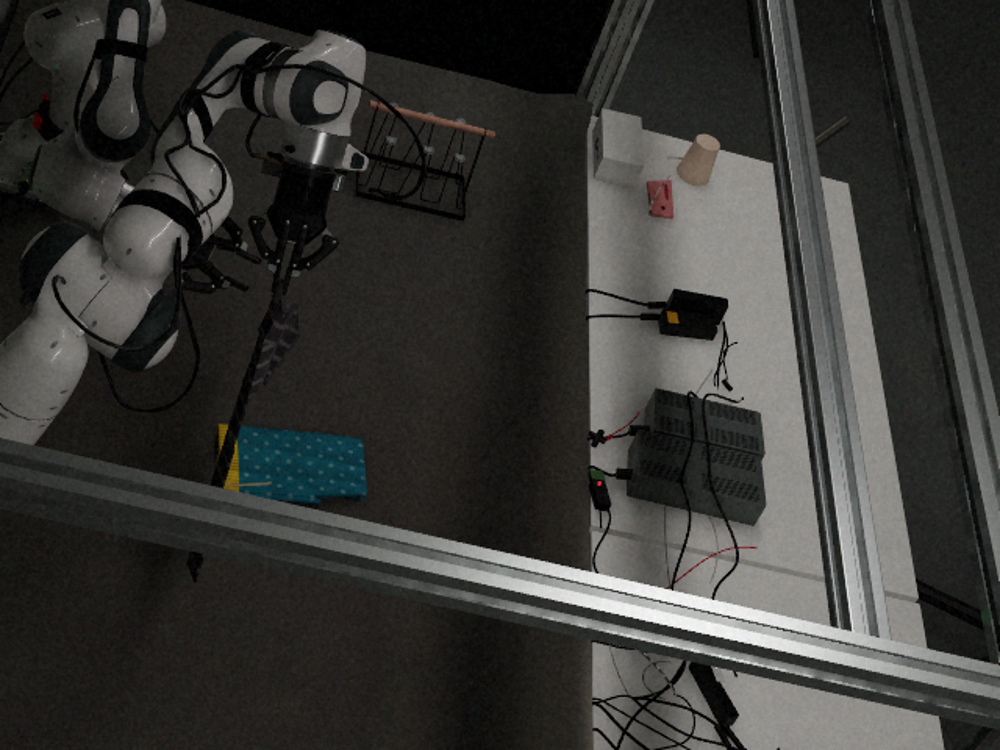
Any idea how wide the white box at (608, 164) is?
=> It measures about 0.11 meters.
